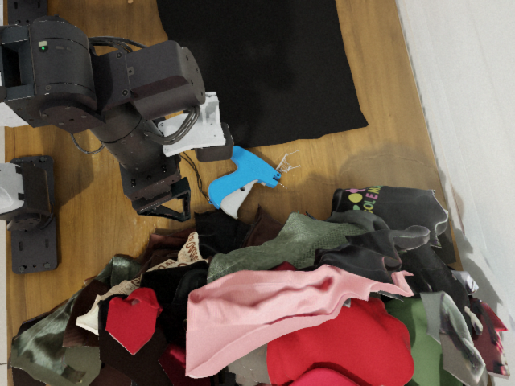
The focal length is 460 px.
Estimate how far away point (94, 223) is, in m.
0.802
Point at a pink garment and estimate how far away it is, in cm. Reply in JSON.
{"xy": [223, 338], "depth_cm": 55.5}
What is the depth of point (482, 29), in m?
0.825
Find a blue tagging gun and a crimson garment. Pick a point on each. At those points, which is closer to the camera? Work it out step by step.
Blue tagging gun: pixel (224, 192), depth ~ 82.4 cm
Crimson garment: pixel (133, 319), depth ~ 58.4 cm
Comparison: 58.4 < 82.4
Closer to the camera: crimson garment
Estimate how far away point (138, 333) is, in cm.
57.8
